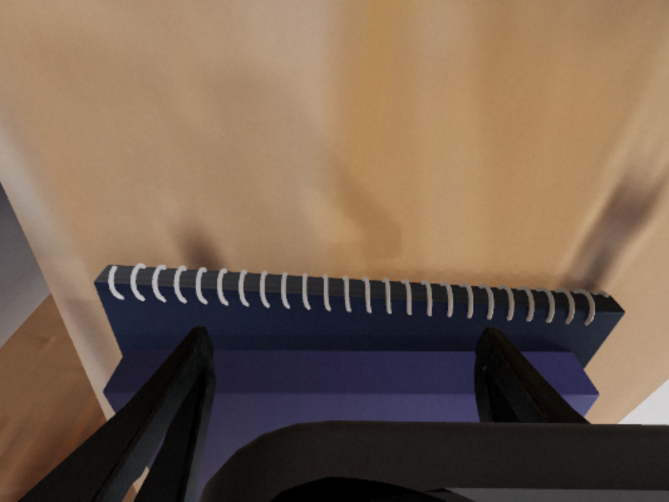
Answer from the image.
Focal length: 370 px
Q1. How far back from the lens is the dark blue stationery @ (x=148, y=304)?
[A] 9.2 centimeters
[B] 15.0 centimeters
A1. B

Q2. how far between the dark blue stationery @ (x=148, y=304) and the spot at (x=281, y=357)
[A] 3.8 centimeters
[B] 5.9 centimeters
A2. B

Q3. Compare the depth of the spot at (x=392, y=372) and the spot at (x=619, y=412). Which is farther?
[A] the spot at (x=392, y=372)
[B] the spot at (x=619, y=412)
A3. B

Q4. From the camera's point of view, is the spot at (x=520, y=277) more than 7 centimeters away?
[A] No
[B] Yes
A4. B

